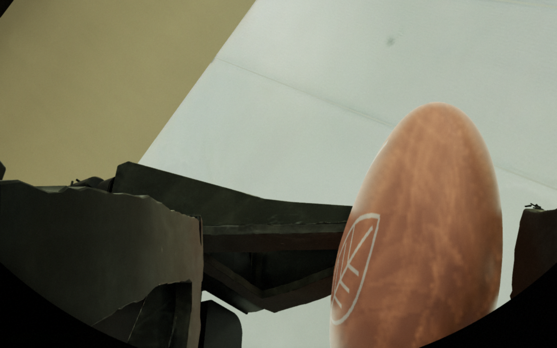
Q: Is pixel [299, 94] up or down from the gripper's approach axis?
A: Down
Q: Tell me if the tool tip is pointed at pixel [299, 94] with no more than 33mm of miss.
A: Yes
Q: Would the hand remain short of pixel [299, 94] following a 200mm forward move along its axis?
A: Yes
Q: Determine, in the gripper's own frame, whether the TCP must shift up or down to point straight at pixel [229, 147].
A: Down
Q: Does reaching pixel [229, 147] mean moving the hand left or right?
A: Left
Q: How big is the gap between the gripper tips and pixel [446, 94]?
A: 270mm
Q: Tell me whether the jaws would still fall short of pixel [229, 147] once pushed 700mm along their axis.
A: No
